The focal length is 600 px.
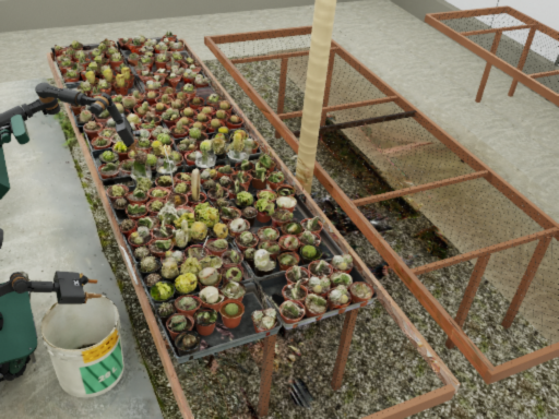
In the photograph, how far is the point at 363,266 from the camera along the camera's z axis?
8.600ft

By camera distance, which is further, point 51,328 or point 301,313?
point 51,328

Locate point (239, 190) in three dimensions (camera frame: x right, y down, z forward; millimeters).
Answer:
(-191, -92, 2886)

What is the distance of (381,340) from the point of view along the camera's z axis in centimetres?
321.0

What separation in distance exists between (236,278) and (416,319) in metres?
1.39

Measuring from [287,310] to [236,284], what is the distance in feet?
0.75

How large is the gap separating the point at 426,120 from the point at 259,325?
2.04 meters

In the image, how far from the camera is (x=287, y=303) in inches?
89.95

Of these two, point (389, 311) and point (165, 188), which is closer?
point (389, 311)

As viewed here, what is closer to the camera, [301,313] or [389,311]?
[301,313]

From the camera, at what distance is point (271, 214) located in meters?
2.73

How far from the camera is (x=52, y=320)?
9.100 feet

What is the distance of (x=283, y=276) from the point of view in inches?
97.85

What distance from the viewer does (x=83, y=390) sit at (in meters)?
2.75

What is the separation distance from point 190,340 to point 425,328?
1.63 meters

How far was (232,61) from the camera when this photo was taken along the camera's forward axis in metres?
4.17

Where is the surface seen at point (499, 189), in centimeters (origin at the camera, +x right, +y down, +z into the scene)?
(119.3, -10.9, 326.3)
